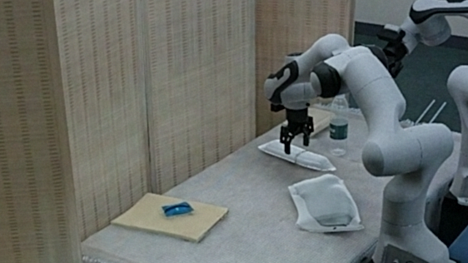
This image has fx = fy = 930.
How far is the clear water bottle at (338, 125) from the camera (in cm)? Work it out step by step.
Real size ≈ 20.6 cm
Endpoints: (337, 155), (339, 96)
Size in the image = √((339 - 337)² + (155 - 96)²) = 59 px
Distance from the camera = focal length · real size / size in the image = 930 · 20.6 / 59 = 324.7 cm
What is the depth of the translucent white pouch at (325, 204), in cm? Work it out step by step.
Real size ≈ 16.7 cm
Endpoints: (298, 211), (352, 199)
Size in the image = √((352 - 298)² + (211 - 199)²) = 55 px
Distance from the camera = focal length · real size / size in the image = 930 · 16.7 / 55 = 282.4 cm
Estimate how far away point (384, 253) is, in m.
2.50
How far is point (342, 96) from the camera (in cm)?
313.8
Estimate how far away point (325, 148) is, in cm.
328.1
